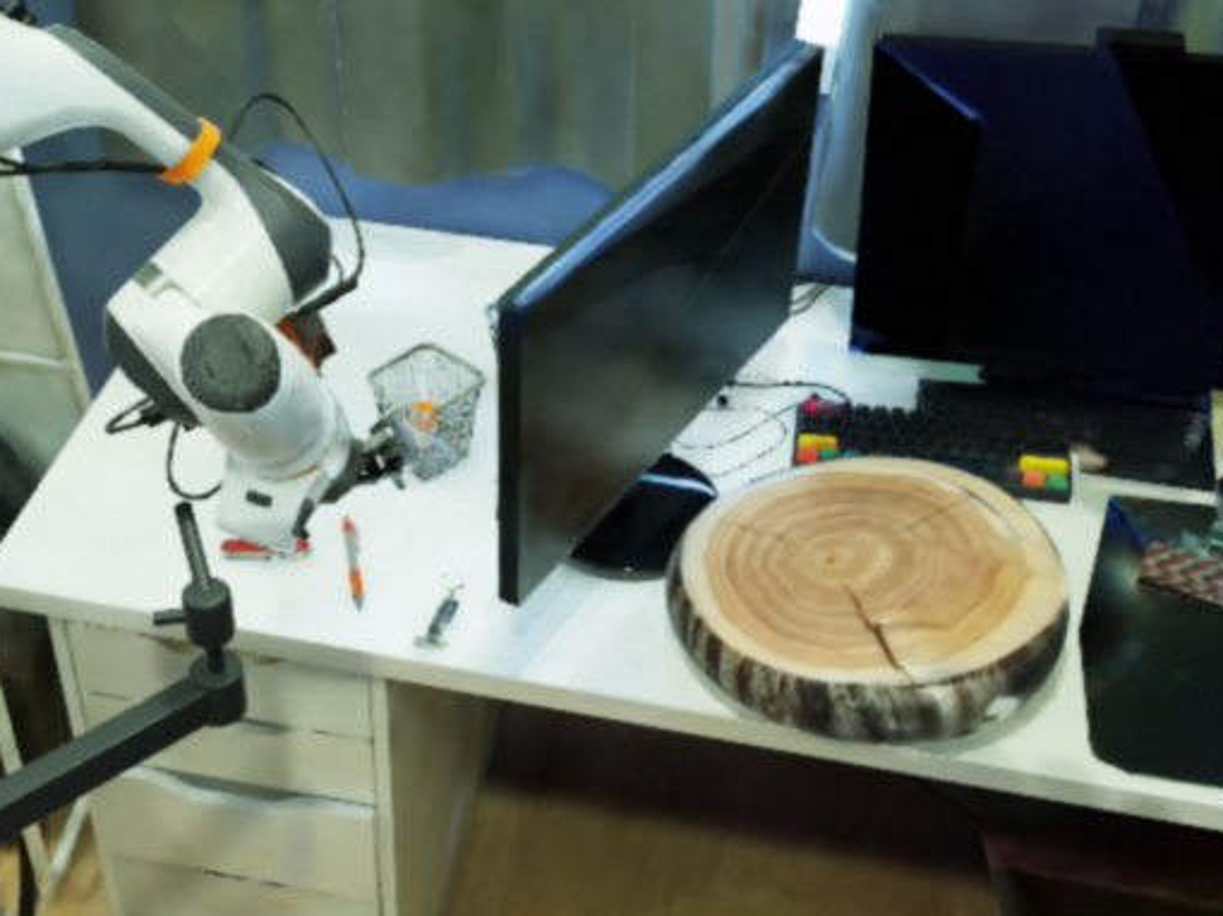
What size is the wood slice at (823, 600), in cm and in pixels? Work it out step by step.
Real span ≈ 38.1 cm
Endpoints: (664, 600), (1068, 600)
Apparent span = 1068 - 664 = 404 px
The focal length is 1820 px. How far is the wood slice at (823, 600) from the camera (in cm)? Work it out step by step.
Depth = focal length * real span / apparent span = 1820 * 38.1 / 404 = 171.6 cm
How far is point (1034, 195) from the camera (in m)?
1.915
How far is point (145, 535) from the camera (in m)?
1.894
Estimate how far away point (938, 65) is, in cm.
183.7
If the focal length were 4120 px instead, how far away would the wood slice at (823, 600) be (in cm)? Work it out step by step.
Depth = focal length * real span / apparent span = 4120 * 38.1 / 404 = 388.5 cm
